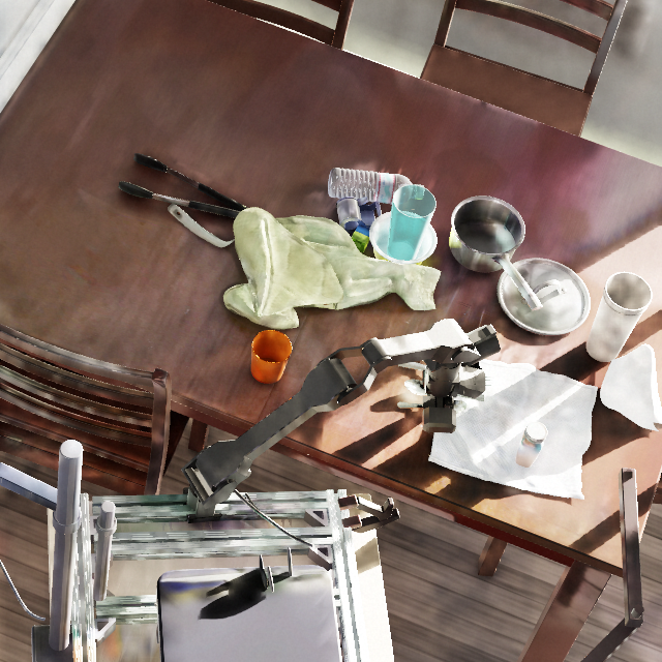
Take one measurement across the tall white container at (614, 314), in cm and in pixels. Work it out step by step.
Real size: about 7.8 cm
Edge pixels: (597, 311), (635, 323)
Size in the image = sqrt((635 - 597)^2 + (323 - 311)^2) = 40 px
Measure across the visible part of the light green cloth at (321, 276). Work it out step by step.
Real size: about 39.0 cm
Edge pixels: (242, 264), (433, 294)
Size in the image = sqrt((433 - 242)^2 + (294 - 264)^2) = 193 px
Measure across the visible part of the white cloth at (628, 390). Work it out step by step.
Real size: about 11.1 cm
Edge pixels: (600, 394), (656, 387)
Size in the image = sqrt((656 - 600)^2 + (394 - 387)^2) = 56 px
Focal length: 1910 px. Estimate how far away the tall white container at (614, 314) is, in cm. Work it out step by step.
Depth = focal length * real size / size in the image = 1910 * 7.8 / 40 = 372.4 cm
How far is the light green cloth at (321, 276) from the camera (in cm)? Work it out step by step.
Depth = focal length * real size / size in the image = 1910 * 39.0 / 193 = 386.0 cm
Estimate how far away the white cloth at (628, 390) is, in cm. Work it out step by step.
Depth = focal length * real size / size in the image = 1910 * 11.1 / 56 = 378.6 cm
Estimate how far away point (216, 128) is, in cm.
403.2
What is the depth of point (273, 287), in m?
3.74
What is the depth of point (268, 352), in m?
3.70
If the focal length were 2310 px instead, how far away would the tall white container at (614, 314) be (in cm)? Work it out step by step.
Depth = focal length * real size / size in the image = 2310 * 7.8 / 40 = 450.4 cm
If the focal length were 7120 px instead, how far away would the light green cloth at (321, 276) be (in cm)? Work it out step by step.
Depth = focal length * real size / size in the image = 7120 * 39.0 / 193 = 1438.8 cm
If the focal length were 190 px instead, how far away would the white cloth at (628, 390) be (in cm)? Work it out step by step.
Depth = focal length * real size / size in the image = 190 * 11.1 / 56 = 37.7 cm
